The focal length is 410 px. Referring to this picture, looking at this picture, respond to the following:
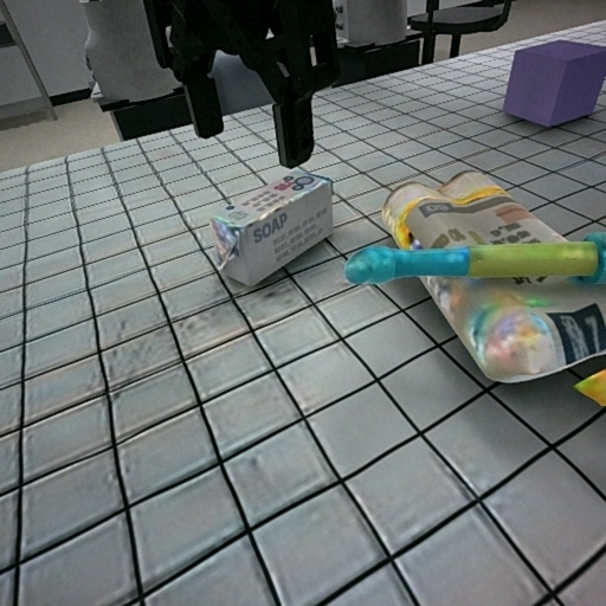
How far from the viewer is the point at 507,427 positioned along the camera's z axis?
0.665 feet

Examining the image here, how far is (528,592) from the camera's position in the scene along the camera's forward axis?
154mm

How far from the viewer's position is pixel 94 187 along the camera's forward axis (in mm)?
463

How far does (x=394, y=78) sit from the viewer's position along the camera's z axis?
66.9 centimetres

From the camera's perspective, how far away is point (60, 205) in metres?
0.437

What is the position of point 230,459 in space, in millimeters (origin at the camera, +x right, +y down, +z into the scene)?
(-36, 77, 204)

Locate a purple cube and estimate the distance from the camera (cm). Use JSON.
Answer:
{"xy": [560, 79], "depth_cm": 43.2}

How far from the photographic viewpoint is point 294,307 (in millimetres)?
283

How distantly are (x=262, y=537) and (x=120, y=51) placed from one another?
0.752 metres

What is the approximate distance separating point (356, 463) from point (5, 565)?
0.159 meters

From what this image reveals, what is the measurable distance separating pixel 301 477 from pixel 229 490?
0.034m

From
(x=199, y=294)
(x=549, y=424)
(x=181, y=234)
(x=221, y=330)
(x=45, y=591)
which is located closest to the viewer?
(x=45, y=591)

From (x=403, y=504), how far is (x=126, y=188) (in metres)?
0.419

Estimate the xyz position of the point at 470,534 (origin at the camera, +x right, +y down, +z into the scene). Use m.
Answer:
(0.069, 0.095, 0.170)

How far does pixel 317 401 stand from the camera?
224mm

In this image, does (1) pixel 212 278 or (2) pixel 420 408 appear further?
(1) pixel 212 278

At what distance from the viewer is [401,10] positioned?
2.746ft

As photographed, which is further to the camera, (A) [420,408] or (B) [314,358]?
(B) [314,358]
